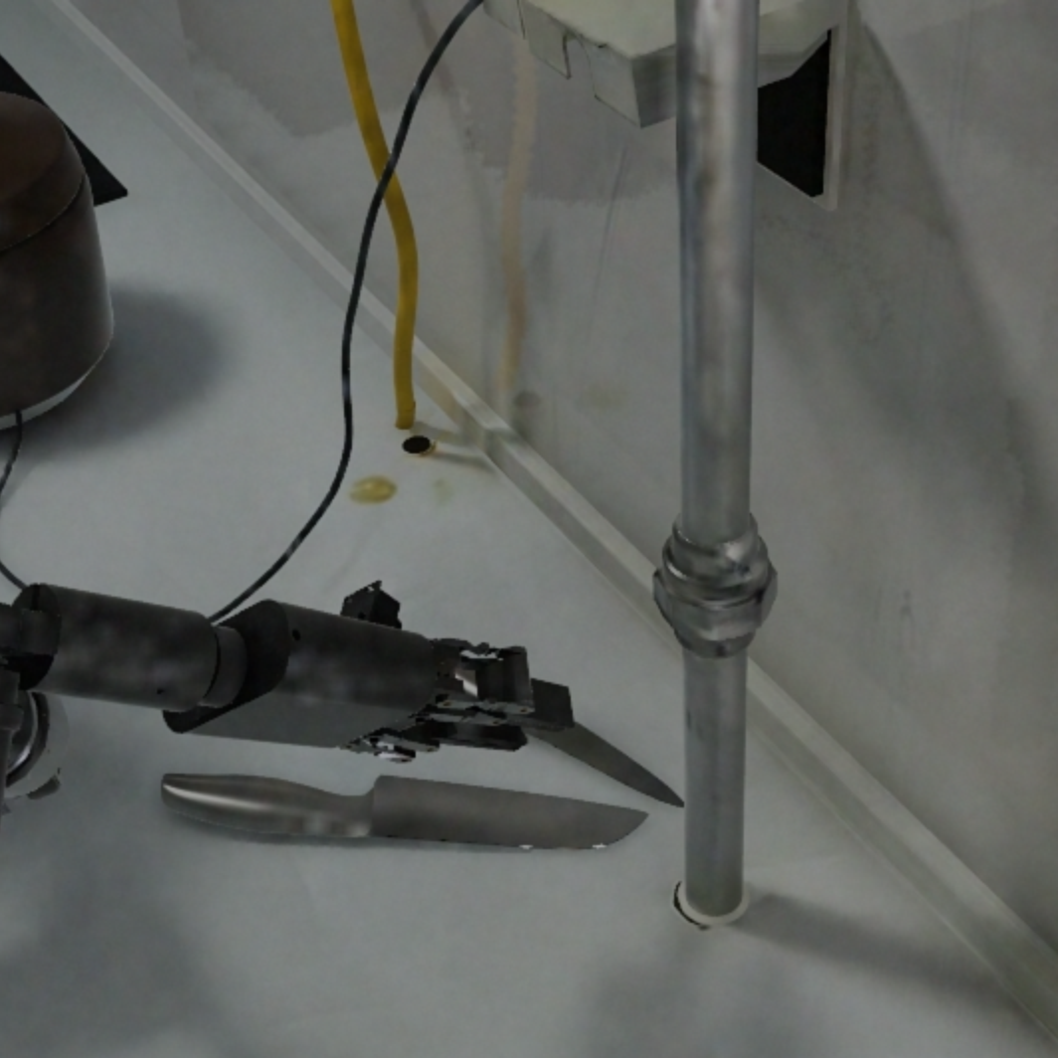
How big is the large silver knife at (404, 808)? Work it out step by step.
Actual size ≈ 29.5 cm
Opposite edges: (161, 794), (642, 822)
Size in the image = √((642 - 161)² + (822 - 794)²) = 482 px
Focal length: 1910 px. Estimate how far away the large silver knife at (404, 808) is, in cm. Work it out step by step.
Distance = focal length · actual size / size in the image = 1910 · 29.5 / 482 = 116.9 cm
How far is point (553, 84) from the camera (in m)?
1.148
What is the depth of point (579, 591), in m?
1.319
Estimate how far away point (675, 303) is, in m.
1.119
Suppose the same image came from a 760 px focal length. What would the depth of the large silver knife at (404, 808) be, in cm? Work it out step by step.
Distance = focal length · actual size / size in the image = 760 · 29.5 / 482 = 46.5 cm
